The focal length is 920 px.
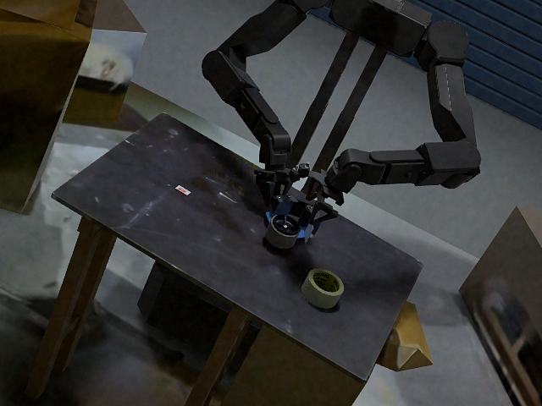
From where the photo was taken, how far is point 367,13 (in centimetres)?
253.9

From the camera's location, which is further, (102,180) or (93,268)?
(93,268)

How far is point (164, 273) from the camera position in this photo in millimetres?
3040

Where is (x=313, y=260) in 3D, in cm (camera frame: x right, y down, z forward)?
(11.7, 15.9, 251.2)

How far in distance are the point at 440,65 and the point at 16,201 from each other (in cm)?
165.2

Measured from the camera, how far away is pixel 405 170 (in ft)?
7.621

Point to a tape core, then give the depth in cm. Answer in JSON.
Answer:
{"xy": [282, 241], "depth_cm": 244.9}

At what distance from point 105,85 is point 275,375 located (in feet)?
6.295

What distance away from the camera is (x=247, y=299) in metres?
2.281

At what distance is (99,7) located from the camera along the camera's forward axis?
3.849m

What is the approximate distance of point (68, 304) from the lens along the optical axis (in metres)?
2.525

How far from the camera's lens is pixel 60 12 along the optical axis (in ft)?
9.386

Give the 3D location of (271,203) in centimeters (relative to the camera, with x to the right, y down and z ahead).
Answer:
(0.1, 0.1, 255.5)

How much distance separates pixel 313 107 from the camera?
2.863m

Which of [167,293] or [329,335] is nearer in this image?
[329,335]

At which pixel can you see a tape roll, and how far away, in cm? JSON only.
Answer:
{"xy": [334, 289], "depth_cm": 241.2}

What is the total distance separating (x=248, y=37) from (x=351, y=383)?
1.019 metres

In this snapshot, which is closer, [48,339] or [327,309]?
[327,309]

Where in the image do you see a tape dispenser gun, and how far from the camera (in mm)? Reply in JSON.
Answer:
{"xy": [287, 207], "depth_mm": 2543}

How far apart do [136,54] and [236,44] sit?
4.346ft
